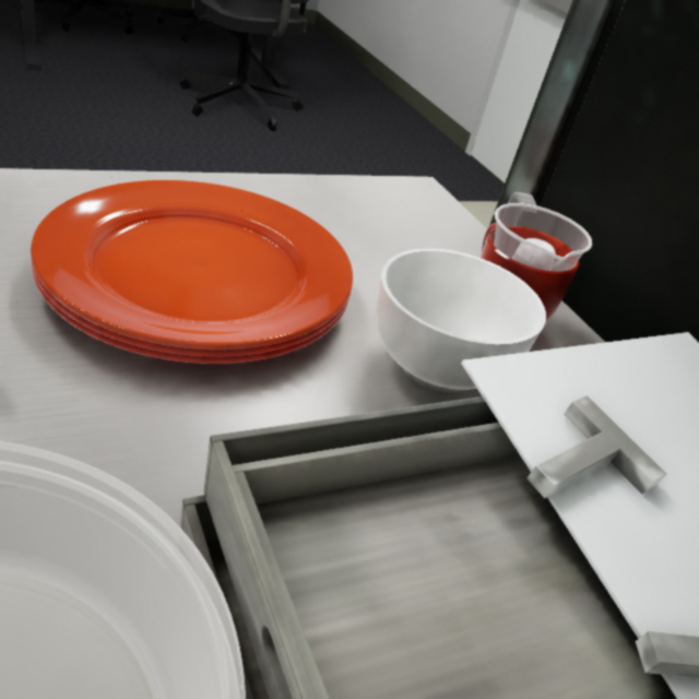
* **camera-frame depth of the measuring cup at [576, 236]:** 62.5 cm
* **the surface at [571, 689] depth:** 31.5 cm
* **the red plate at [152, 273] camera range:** 57.0 cm
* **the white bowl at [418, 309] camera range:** 59.7 cm
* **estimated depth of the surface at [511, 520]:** 38.9 cm
